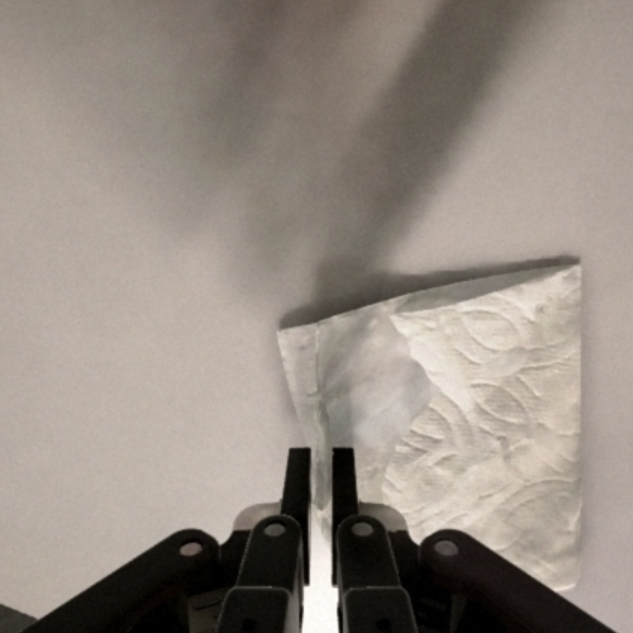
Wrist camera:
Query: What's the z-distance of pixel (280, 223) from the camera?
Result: 5.5 in
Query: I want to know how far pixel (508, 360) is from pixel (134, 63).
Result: 5.3 in
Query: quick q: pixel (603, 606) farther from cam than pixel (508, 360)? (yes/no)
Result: Yes
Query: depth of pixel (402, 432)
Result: 6.3 in
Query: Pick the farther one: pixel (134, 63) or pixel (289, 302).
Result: Pixel (289, 302)
